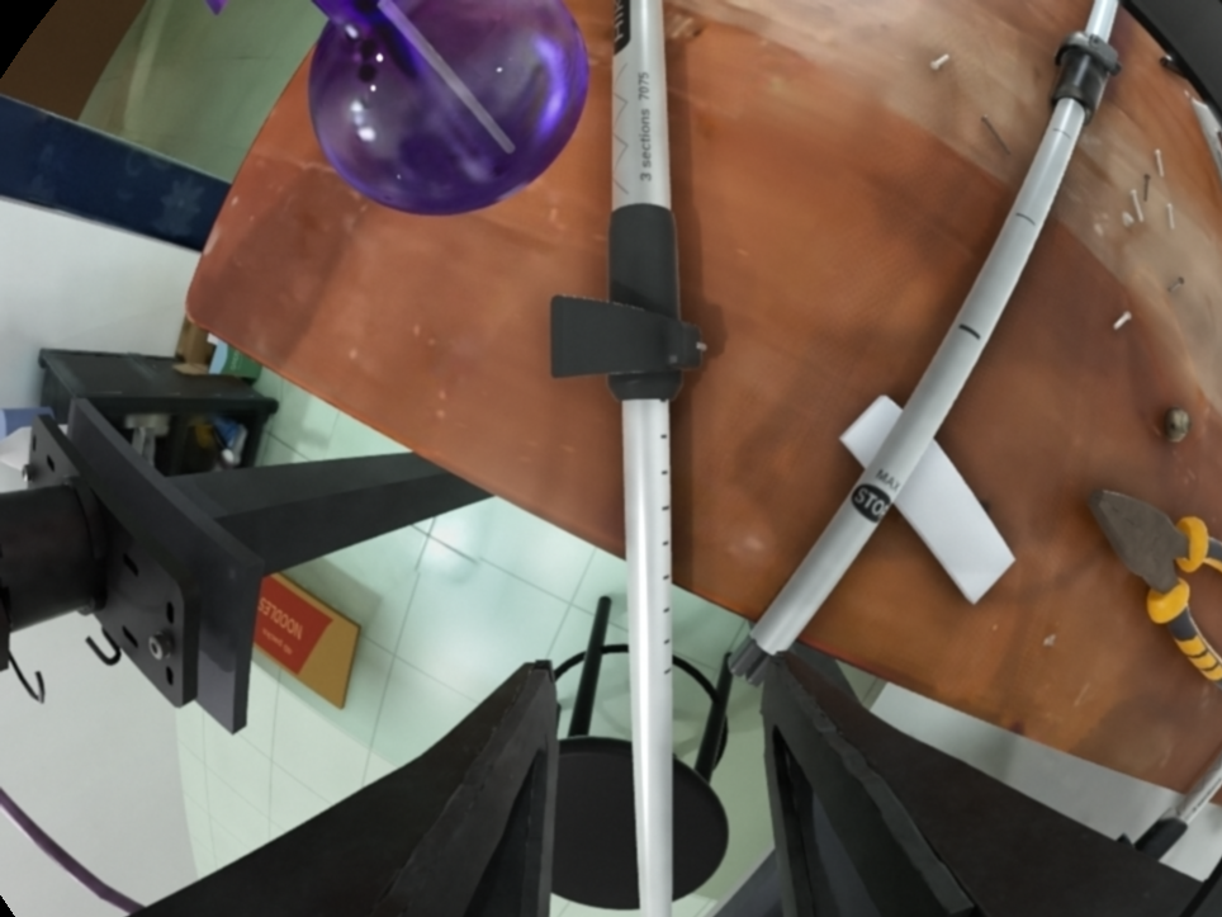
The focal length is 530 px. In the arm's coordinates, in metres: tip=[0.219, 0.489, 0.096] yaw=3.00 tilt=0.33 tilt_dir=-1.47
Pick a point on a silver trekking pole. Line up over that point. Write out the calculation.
Silver trekking pole: pixel (639, 247)
Going straight down, the gripper lands at: (674, 568)
Offset right in the image ≈ -0.006 m
Offset up in the image ≈ 0.101 m
Image right, in the arm's axes = (cos(yaw), sin(yaw)) = (cos(3.00), sin(3.00)) = (-0.990, 0.141)
Image up, in the arm's axes = (-sin(yaw), cos(yaw)) = (-0.141, -0.990)
Move = offset right × image right + offset up × image up = -0.006 × (-0.990, 0.141) + 0.101 × (-0.141, -0.990) = (-0.008, -0.101) m
Target = tip + move = (0.219, 0.489) + (-0.008, -0.101) = (0.211, 0.388) m
Length of the move = √((-0.008)² + (-0.101)²) = 0.101 m
Lined up before moving (within 0.02 m)? 0.101 ≥ 0.02, so no
